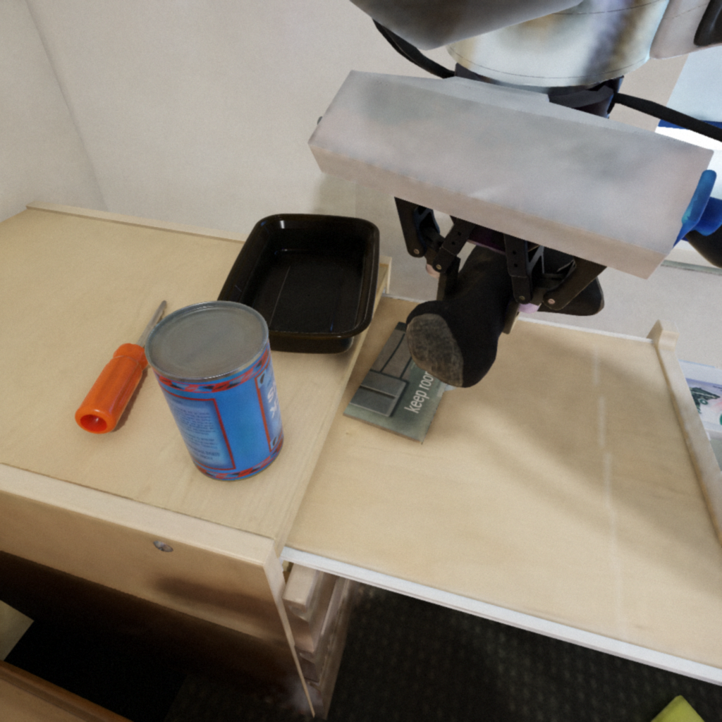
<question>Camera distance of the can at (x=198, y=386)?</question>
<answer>In this image, the depth of the can at (x=198, y=386) is roughly 10 in.</answer>
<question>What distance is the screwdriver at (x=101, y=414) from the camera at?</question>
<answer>The estimated depth of the screwdriver at (x=101, y=414) from the camera is 13 in.</answer>
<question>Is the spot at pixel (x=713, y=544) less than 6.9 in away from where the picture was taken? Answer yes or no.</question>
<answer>no</answer>
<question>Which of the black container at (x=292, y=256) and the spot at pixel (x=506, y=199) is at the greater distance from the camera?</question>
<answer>Measured from the camera, the farther of the black container at (x=292, y=256) and the spot at pixel (x=506, y=199) is the black container at (x=292, y=256).</answer>
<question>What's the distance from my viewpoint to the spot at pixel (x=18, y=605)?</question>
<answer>In this image, the depth of the spot at pixel (x=18, y=605) is roughly 28 in.</answer>
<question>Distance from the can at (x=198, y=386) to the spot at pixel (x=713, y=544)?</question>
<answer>The vector from the spot at pixel (x=713, y=544) to the can at (x=198, y=386) has a length of 16 in.</answer>
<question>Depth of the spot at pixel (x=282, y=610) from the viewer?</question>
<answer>The photo places the spot at pixel (x=282, y=610) at a depth of 14 in.</answer>
